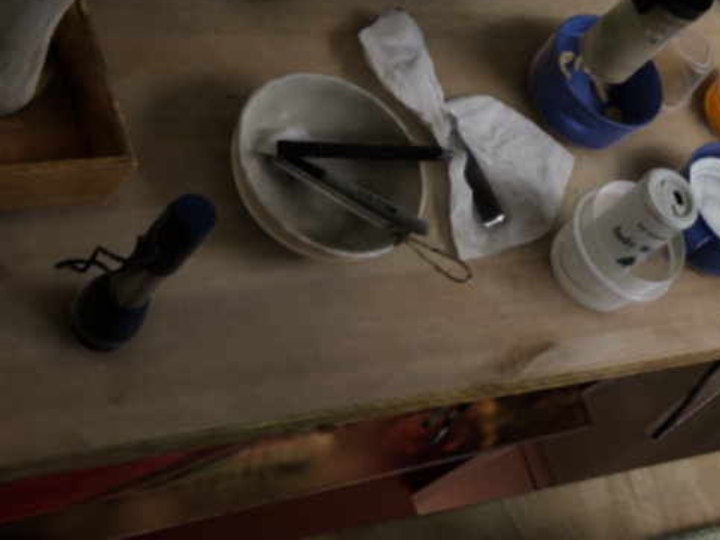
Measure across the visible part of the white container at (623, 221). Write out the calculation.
Physical size ≈ 4.6 cm
Edges: (627, 190), (666, 242)
Size in the image = √((666 - 627)² + (242 - 190)²) = 65 px
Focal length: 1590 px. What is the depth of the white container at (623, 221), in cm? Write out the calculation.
Distance from the camera = focal length · physical size / size in the image = 1590 · 4.6 / 65 = 112.5 cm
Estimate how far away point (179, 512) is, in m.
1.394
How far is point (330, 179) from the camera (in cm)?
109.4
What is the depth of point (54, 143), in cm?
101.8
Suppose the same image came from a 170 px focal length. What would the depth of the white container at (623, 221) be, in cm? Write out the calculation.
Distance from the camera = focal length · physical size / size in the image = 170 · 4.6 / 65 = 12.0 cm
